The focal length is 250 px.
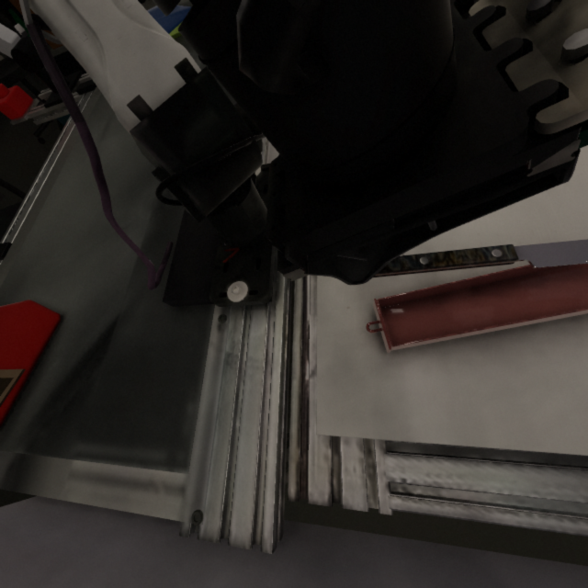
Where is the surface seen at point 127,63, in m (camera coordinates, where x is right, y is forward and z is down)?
(-0.100, 0.148, -0.138)

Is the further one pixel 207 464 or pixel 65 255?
pixel 65 255

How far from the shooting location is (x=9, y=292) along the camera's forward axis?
0.417 m

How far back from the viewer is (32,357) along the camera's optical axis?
0.335 meters

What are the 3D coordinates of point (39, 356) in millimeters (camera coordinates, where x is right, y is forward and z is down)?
(-350, 342, 87)

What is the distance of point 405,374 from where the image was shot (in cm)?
22.6

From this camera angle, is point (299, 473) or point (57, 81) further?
point (299, 473)

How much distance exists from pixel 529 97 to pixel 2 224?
1709 mm

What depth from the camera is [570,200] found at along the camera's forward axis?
9.67 inches

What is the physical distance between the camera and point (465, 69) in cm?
7.1

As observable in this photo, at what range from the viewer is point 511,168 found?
6.4cm

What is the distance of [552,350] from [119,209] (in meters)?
0.591

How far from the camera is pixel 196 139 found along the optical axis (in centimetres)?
17.0

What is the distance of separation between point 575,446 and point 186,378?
339mm

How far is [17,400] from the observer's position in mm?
325

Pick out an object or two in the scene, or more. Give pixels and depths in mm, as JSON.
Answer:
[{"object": "red brown cutlery tray", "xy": [453, 305], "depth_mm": 235}, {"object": "brown handled utensil", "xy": [564, 255], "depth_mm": 163}]

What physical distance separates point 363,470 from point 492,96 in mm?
257

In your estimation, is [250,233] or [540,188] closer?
[540,188]
